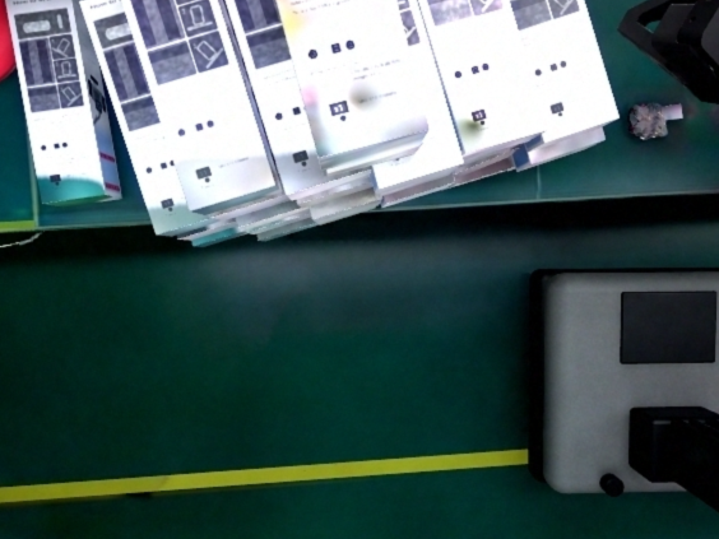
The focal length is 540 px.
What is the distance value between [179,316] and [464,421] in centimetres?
73.8

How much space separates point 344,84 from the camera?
0.300m

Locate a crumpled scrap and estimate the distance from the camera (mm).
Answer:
(639, 120), 584 mm

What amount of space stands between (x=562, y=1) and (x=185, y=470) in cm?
126.1

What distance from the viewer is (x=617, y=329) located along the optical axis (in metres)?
1.103

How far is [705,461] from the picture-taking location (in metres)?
0.910

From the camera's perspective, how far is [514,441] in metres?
1.314

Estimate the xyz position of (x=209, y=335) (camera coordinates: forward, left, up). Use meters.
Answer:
(1.289, 0.359, -0.159)

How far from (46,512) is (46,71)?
117.7cm

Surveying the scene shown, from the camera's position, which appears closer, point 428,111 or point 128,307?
point 428,111

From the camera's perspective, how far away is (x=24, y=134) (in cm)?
57.9

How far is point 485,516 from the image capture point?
4.325 feet

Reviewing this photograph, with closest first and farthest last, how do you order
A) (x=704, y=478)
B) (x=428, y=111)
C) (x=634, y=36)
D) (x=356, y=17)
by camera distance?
(x=356, y=17), (x=634, y=36), (x=428, y=111), (x=704, y=478)

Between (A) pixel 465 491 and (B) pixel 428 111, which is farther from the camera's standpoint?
(A) pixel 465 491

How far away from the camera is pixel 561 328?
1108 millimetres

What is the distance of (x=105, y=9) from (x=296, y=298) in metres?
0.885

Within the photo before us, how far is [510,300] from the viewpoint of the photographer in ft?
4.276

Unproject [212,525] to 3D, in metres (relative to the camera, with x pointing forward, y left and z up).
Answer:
(1.303, 0.360, -0.627)
